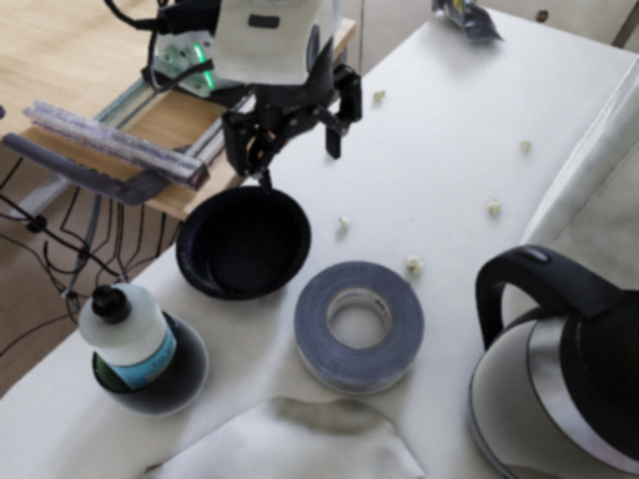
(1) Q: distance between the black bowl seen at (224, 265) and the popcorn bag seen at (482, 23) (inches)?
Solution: 27.1
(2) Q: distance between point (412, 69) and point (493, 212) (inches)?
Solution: 14.8
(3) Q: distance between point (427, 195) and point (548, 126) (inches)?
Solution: 10.8
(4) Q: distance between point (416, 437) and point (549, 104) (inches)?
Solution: 24.9
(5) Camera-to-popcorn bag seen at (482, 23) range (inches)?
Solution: 31.5
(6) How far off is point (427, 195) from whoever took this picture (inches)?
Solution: 25.1
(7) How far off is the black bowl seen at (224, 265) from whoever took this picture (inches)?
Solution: 22.8
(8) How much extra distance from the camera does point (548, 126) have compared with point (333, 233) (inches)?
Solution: 4.1
